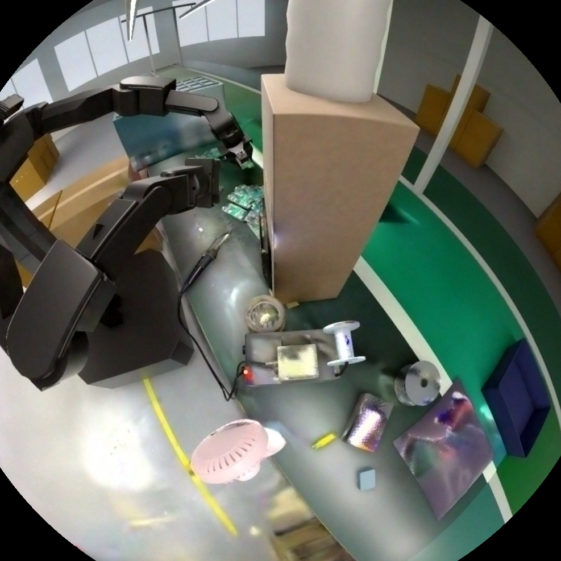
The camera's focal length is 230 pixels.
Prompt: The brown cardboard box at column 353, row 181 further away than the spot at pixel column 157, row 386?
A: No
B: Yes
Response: A

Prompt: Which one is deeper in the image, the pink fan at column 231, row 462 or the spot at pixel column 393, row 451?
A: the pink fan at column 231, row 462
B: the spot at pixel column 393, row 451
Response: B

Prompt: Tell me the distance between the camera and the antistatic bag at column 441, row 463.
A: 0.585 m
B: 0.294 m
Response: B

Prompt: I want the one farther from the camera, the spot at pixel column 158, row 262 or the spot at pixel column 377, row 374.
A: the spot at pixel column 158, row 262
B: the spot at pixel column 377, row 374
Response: A

